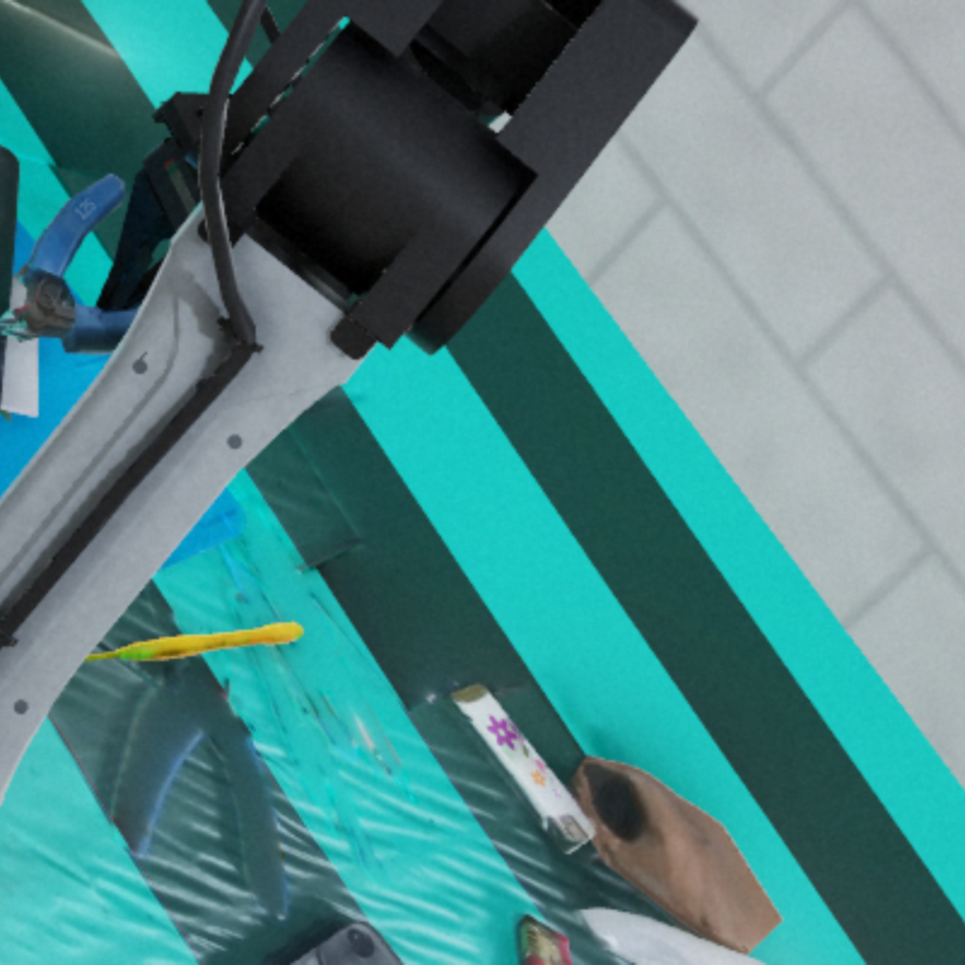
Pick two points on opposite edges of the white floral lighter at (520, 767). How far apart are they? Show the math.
Real span ≈ 8.6 cm
Endpoints: (459, 690), (582, 844)
Span in the image = √((582 − 459)² + (844 − 690)²) = 197 px
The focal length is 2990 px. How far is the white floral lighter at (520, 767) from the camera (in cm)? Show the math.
Depth = focal length × real span / span in the image = 2990 × 8.6 / 197 = 130.5 cm
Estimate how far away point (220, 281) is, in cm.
81.5
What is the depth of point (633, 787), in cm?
129.5
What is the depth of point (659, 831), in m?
1.299
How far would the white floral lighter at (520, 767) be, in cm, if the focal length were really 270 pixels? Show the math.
Depth = focal length × real span / span in the image = 270 × 8.6 / 197 = 11.8 cm
